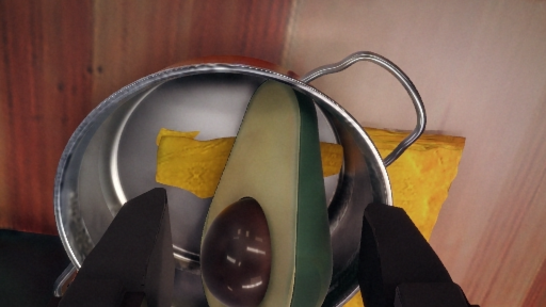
<question>Please tell me whether the point at (362, 265) or the point at (291, 44) is farther from the camera.
A) the point at (362, 265)
B) the point at (291, 44)</question>
<answer>B) the point at (291, 44)</answer>
<question>camera to the point at (175, 134) distance pls
A) 9.5 centimeters
B) 18.8 centimeters
C) 4.8 centimeters</question>
<answer>B) 18.8 centimeters</answer>
<question>At what distance from the camera does the point at (543, 60) appear?
A) 9.3 centimeters
B) 2.3 centimeters
C) 18.7 centimeters
D) 4.7 centimeters</question>
<answer>C) 18.7 centimeters</answer>
<question>The point at (543, 60) from the point at (362, 265), distance?
A) 9.3 centimeters
B) 20.5 centimeters
C) 30.4 centimeters
D) 13.8 centimeters</question>
<answer>A) 9.3 centimeters</answer>
<question>Determine whether the point at (32, 102) is located at a distance greater than 30 centimeters from the camera.
A) Yes
B) No</question>
<answer>B) No</answer>
<question>Between the point at (131, 116) and the point at (291, 44), what's the distance?
A) 2.2 centimeters
B) 8.9 centimeters
C) 3.5 centimeters
D) 5.6 centimeters</question>
<answer>D) 5.6 centimeters</answer>
